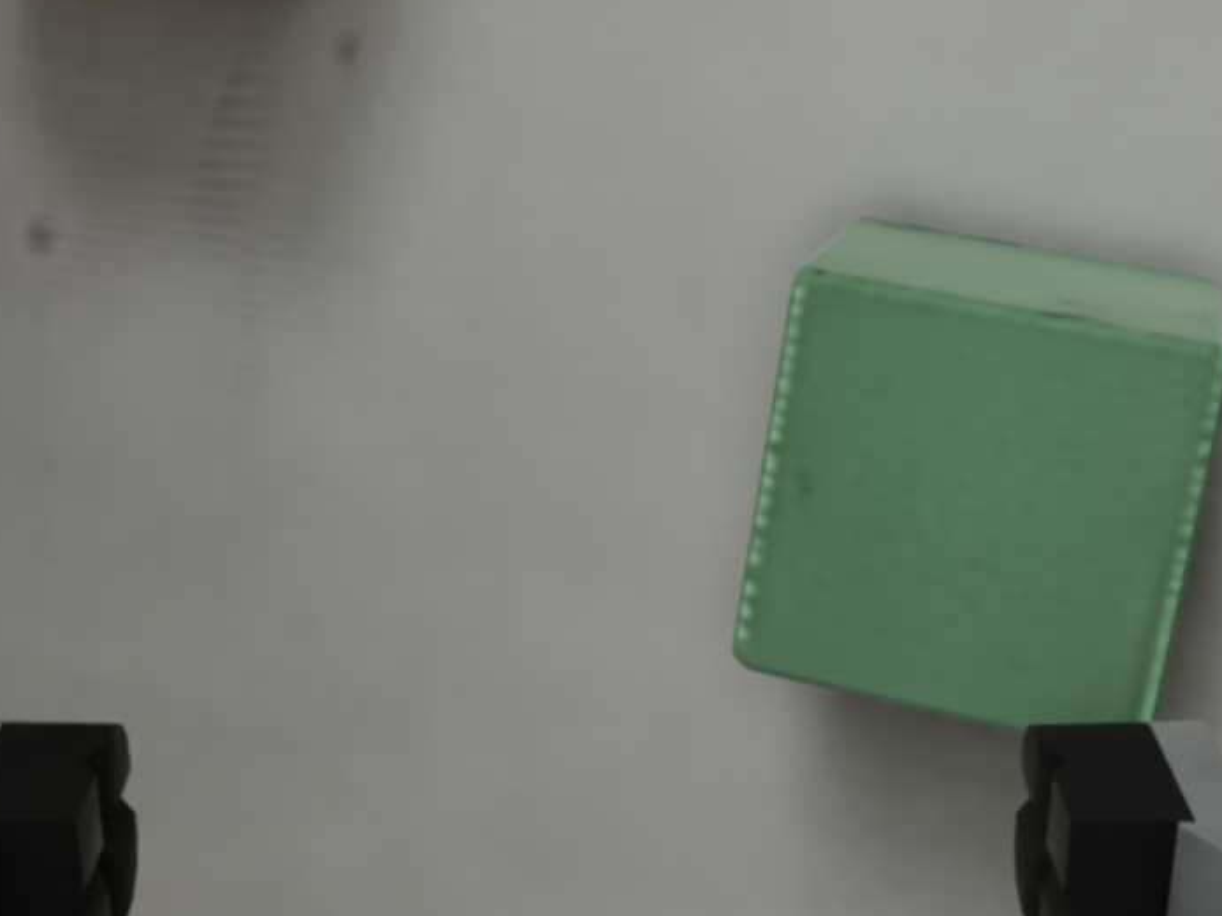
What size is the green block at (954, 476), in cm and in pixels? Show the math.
Physical span ≈ 4.7 cm
Edge pixels: (765, 442), (1199, 521)
Span in pixels = √((1199 − 765)² + (521 − 442)²) = 441 px
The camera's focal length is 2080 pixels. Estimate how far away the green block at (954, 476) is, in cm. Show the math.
Distance from the camera = focal length × physical span / span in pixels = 2080 × 4.7 / 441 = 22.2 cm
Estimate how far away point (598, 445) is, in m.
0.286
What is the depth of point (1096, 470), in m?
0.221
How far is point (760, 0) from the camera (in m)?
0.268
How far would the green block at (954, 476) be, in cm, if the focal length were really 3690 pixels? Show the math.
Distance from the camera = focal length × physical span / span in pixels = 3690 × 4.7 / 441 = 39.3 cm
